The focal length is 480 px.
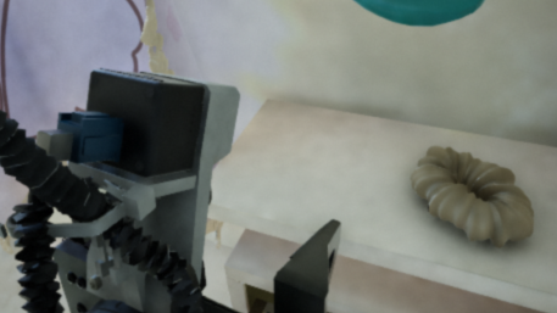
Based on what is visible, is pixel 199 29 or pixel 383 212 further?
pixel 199 29

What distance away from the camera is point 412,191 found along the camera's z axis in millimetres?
299

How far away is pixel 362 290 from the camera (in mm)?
355

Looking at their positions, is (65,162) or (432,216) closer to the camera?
(432,216)

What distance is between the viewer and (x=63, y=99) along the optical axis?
1.531 feet

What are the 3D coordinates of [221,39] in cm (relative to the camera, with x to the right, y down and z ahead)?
(-4.6, -9.3, 37.3)

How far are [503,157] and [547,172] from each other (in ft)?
0.082

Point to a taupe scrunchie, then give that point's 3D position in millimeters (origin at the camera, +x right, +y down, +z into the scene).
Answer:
[466,186], at (103, 16, 275)

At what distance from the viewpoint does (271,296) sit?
46.0cm

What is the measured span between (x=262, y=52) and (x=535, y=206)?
0.677 ft

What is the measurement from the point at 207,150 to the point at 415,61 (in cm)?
20.7

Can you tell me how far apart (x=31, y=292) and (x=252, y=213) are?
0.180 meters

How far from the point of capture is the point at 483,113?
32.7 cm

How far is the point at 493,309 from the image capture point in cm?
33.9

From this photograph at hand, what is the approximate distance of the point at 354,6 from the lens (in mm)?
315

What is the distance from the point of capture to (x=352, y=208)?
29.1 cm

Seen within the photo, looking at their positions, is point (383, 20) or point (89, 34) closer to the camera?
point (383, 20)

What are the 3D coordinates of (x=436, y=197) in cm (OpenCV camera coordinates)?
(8.5, 2.2, 26.9)
